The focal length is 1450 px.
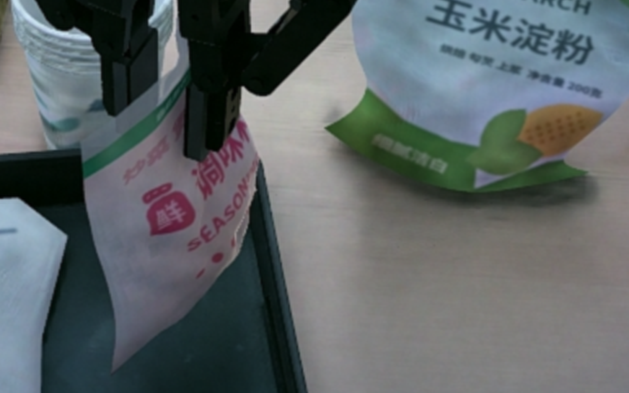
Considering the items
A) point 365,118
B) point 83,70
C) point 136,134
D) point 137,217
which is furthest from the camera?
point 365,118

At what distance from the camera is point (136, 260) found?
1.762 feet

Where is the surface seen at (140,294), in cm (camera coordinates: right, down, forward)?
(-6.6, 3.7, 55.3)

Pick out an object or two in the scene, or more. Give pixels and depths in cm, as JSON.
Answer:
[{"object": "small white packet", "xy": [163, 266], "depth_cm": 54.5}]

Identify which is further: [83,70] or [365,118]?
[365,118]

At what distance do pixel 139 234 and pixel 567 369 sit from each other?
23.1cm

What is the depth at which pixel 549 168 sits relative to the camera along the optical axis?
714mm

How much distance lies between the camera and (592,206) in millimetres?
726

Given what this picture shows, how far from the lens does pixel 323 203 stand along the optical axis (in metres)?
0.71

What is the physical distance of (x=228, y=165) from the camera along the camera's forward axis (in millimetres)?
547

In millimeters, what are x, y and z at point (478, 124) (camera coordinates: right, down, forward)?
(78, -34, 686)

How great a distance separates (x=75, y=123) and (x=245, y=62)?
222mm

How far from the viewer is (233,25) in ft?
1.60

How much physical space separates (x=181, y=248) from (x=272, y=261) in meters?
0.10

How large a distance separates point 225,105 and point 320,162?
0.24 metres

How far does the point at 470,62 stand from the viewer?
662 mm

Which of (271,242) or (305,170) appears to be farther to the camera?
(305,170)

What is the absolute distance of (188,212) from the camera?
53.2 cm
